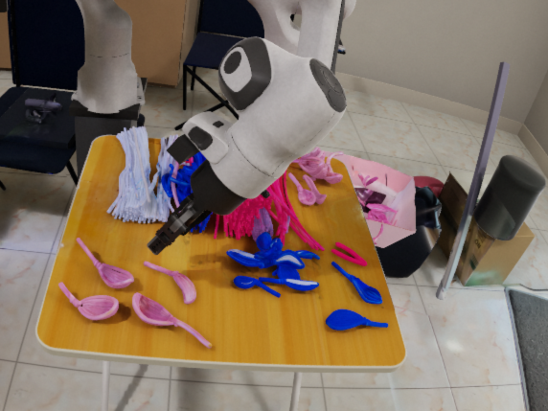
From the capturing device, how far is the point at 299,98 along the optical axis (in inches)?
20.74

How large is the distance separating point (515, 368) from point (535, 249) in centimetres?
72.5

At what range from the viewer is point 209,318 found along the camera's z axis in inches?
27.91

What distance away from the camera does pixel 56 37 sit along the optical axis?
1373mm

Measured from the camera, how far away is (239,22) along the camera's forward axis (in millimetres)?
2117

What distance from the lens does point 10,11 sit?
1.308m

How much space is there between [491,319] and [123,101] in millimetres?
1342

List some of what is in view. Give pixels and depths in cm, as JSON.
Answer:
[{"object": "light pink petal", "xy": [106, 308], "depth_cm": 66.8}, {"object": "dark grey canister", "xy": [511, 207], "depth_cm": 136.6}]

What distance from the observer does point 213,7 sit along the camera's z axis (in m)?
2.067

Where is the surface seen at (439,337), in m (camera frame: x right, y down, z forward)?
(0.521, 0.397, 1.401)

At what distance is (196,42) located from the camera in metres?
2.017

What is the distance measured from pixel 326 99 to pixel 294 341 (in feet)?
1.219

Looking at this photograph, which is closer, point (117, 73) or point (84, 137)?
point (117, 73)

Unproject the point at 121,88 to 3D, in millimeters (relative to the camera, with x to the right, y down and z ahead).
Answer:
(-354, -281, 1077)

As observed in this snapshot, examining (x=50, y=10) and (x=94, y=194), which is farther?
(x=50, y=10)

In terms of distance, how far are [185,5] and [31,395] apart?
172.0 centimetres

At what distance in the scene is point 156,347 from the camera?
647 mm
